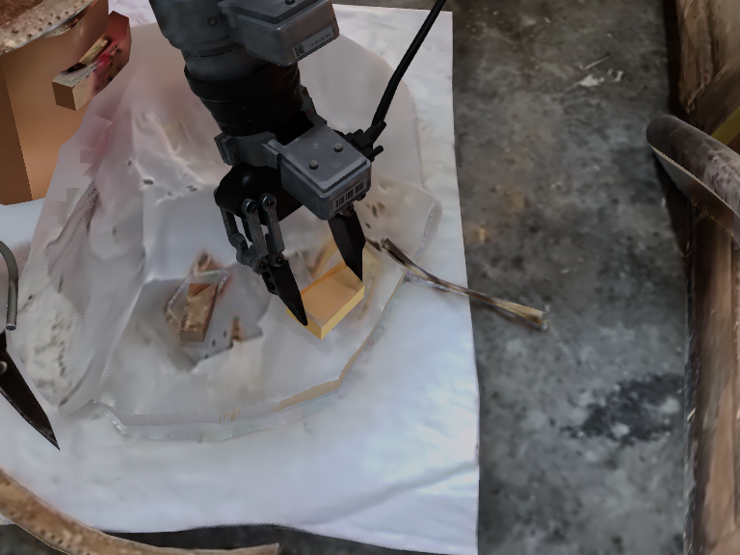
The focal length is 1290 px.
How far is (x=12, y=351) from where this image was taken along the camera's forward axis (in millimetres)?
941

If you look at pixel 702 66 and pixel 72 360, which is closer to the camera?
pixel 72 360

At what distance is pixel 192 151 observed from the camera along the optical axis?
932mm

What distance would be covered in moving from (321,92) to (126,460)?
0.309 m

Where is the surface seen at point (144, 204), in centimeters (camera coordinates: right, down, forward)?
(-15.9, -5.1, 91.7)

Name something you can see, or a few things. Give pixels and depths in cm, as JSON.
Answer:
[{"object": "twisted brown strip", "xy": [530, 315], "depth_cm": 97.7}, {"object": "scissors", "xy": [1, 378], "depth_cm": 91.9}, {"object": "pale tan wood block", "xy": [325, 302], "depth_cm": 89.2}]

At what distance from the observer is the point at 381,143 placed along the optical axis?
1.022 meters

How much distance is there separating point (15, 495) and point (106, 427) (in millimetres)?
76

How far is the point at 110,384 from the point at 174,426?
0.054 meters

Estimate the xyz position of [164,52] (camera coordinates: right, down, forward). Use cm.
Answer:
(-14.8, -16.2, 93.9)

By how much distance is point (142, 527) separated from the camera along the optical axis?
2.867ft

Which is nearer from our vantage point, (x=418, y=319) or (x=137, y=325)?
(x=137, y=325)

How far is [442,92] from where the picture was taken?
110.5 centimetres

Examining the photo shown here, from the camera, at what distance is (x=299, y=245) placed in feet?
3.063

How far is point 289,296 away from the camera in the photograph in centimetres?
86.2

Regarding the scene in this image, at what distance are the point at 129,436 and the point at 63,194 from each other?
187 millimetres

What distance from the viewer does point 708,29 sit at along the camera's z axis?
111.7 centimetres

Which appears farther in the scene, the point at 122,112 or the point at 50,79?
the point at 122,112
